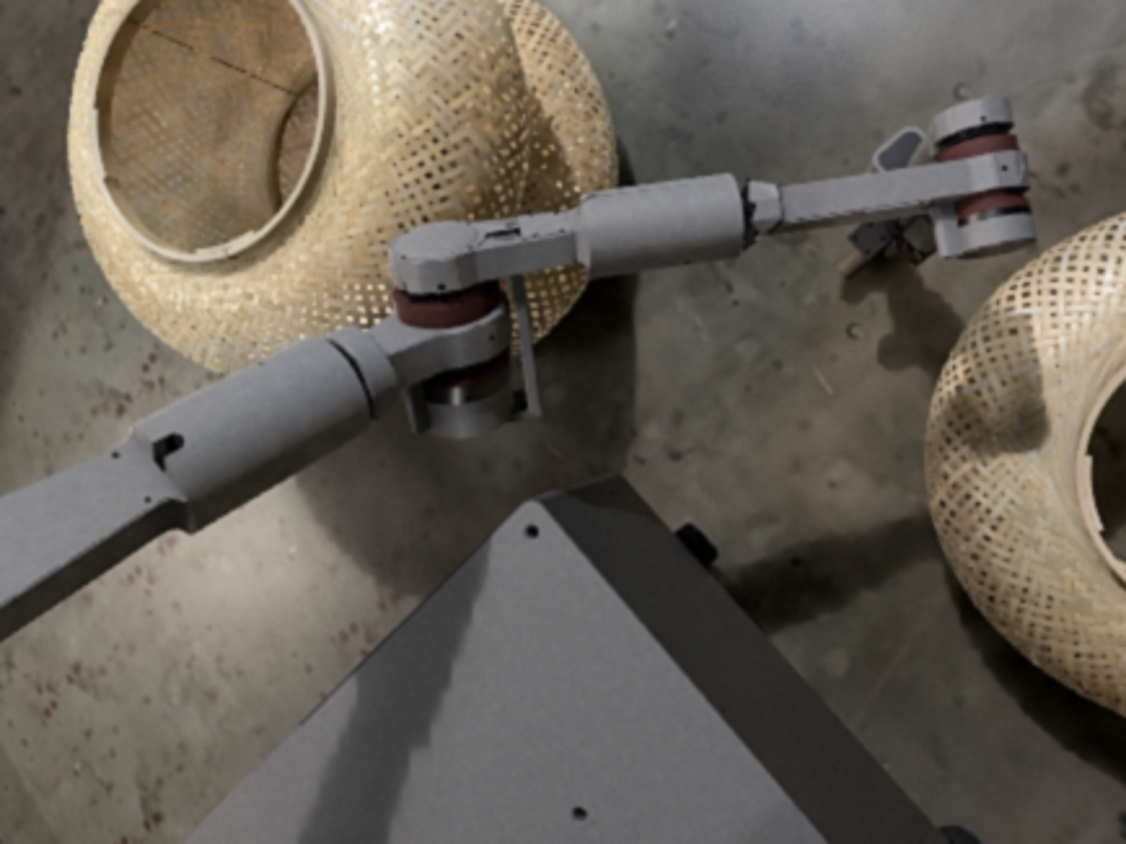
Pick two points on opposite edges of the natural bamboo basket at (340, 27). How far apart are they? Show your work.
True size ≈ 39.7 cm
Edges: (67, 143), (530, 143)
Apparent size = 530 − 67 = 463 px
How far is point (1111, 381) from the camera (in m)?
0.675
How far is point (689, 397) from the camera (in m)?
0.992
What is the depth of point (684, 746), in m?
0.596
